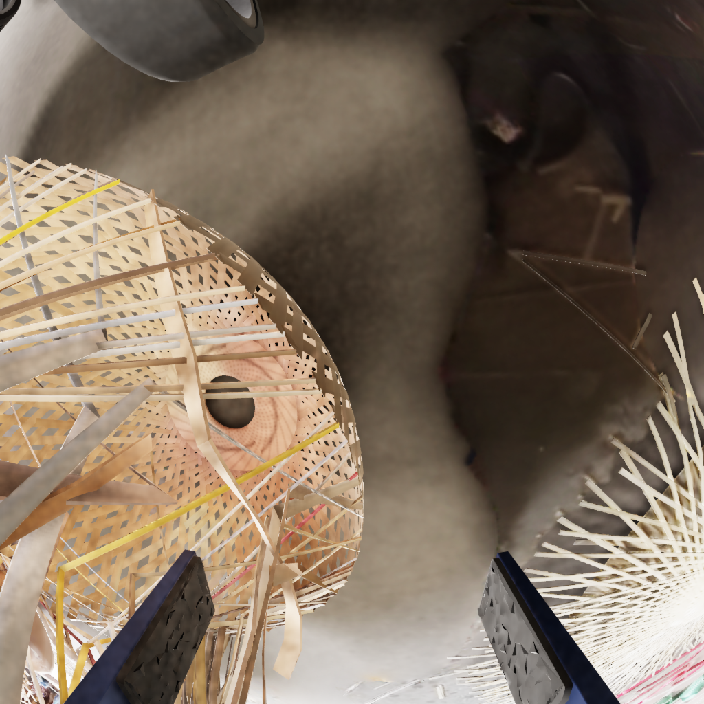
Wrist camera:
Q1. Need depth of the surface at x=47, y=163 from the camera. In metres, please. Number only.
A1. 0.06

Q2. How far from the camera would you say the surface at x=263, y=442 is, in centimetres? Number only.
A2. 23

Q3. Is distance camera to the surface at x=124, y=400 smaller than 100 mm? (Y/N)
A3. Y

